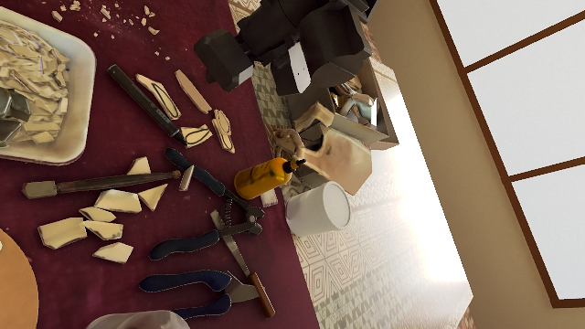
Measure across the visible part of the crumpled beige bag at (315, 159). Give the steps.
Actual span ≈ 13.6 cm
Endpoints: (299, 179), (340, 131)
Span in pixels = √((340 - 299)² + (179 - 131)²) = 63 px
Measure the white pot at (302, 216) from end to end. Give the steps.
Actual span ≈ 11.8 cm
Endpoints: (286, 218), (350, 202)
Span in pixels = √((350 - 286)² + (218 - 202)²) = 66 px
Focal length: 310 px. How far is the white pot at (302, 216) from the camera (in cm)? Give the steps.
Distance from the camera = focal length · actual span / span in pixels = 310 · 11.8 / 66 = 55.4 cm
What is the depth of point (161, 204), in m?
0.397
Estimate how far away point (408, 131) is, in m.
1.284
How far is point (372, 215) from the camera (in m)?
0.813
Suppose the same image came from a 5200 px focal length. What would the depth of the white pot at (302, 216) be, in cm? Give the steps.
Distance from the camera = focal length · actual span / span in pixels = 5200 · 11.8 / 66 = 929.7 cm
